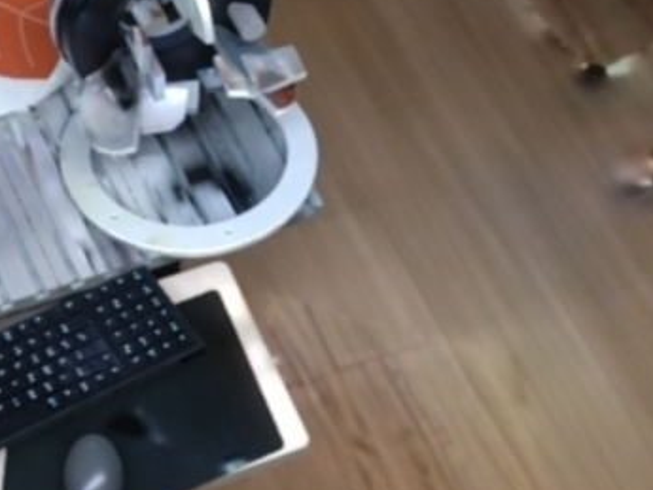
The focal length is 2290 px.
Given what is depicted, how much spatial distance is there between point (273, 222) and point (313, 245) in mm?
933

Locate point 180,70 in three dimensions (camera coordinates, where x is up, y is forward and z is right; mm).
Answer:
(197, 2596, -165)

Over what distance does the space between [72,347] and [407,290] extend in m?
1.08

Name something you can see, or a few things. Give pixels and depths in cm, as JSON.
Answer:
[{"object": "mouse", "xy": [95, 456], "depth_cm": 231.3}]

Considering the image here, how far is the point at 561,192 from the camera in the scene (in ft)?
11.66

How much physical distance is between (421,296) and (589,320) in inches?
9.85

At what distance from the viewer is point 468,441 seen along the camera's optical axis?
3261 mm

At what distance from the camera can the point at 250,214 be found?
8.308ft

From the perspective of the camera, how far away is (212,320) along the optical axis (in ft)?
8.10

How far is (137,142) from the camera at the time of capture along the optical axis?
8.149 ft

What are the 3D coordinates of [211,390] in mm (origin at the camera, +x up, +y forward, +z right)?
(-154, 2413, -122)

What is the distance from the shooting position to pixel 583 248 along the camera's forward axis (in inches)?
137.40

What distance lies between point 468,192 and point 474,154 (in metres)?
0.08

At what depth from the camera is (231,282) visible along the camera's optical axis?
2505mm

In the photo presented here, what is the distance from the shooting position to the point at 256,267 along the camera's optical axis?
342.6cm
